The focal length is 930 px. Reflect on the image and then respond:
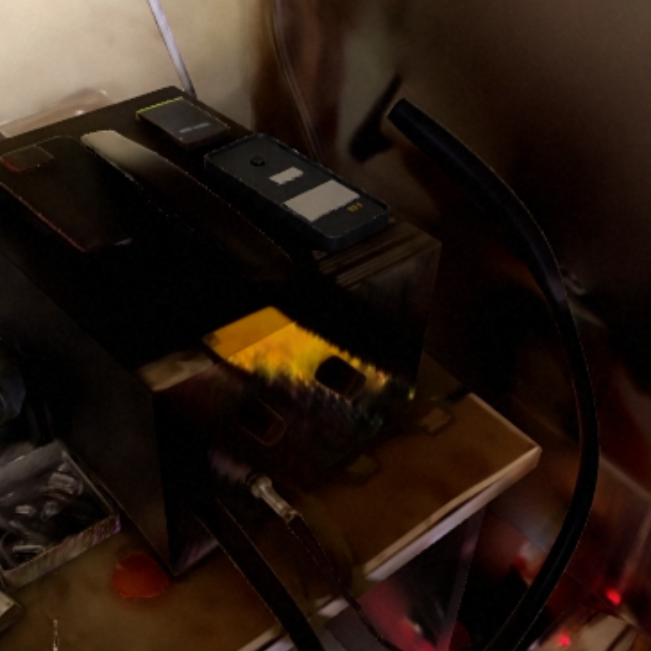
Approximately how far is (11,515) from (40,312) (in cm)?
13.0

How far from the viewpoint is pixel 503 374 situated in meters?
0.927

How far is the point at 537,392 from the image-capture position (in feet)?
2.952

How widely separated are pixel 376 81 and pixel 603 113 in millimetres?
252

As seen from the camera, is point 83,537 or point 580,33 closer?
point 83,537

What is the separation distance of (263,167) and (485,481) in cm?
23.5

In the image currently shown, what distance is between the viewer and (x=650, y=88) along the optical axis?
2.215 feet

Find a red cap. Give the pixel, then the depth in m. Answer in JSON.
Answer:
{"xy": [140, 569], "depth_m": 0.507}

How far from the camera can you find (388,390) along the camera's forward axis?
576 mm

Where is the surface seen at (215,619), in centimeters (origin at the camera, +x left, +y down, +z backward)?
(5.9, 15.8, -49.1)

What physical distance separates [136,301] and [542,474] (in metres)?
0.594

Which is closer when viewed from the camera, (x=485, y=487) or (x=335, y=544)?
(x=335, y=544)

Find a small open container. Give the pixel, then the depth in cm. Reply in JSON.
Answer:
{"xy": [0, 481], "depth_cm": 54.4}

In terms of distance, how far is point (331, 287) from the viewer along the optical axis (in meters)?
0.491

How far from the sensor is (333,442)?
0.561 meters

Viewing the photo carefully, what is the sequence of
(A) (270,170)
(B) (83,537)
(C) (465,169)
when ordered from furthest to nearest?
(C) (465,169)
(A) (270,170)
(B) (83,537)

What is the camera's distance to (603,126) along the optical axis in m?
0.718

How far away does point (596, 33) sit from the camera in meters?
0.690

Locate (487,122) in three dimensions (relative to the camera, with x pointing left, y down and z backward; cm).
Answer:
(-13.9, -17.4, -80.6)

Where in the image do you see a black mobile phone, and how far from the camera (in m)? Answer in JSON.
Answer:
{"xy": [245, 169], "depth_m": 0.558}
